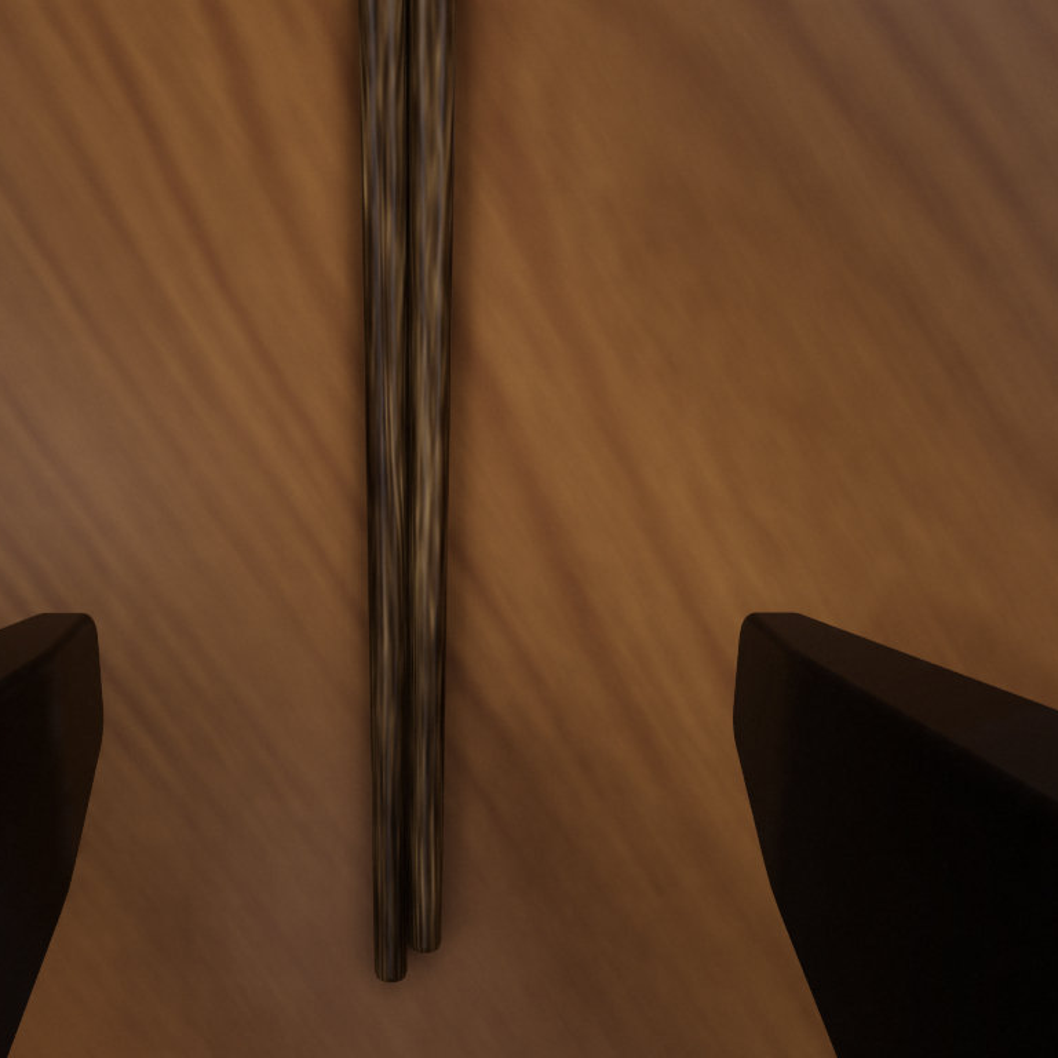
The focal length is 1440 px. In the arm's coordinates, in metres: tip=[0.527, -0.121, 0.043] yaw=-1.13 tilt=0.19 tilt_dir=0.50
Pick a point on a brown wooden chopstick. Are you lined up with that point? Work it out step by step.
Brown wooden chopstick: pixel (374, 102)
Where the gripper would land: (418, 581)
Gap right in the image ≈ -0.005 m
Gap up in the image ≈ 0.050 m
Image right, in the arm's axes = (cos(yaw), sin(yaw)) = (cos(-1.13), sin(-1.13)) = (0.427, -0.904)
Image up, in the arm's axes = (-sin(yaw), cos(yaw)) = (0.904, 0.427)
Move = gap right × image right + gap up × image up = -0.005 × (0.427, -0.904) + 0.050 × (0.904, 0.427) = (0.043, 0.026) m
New position = tip + move = (0.527, -0.121) + (0.043, 0.026) = (0.570, -0.095) m
Length of the move = √(0.043² + 0.026²) = 0.050 m
Lined up (within 0.02 m)? 0.050 ≥ 0.02, so no
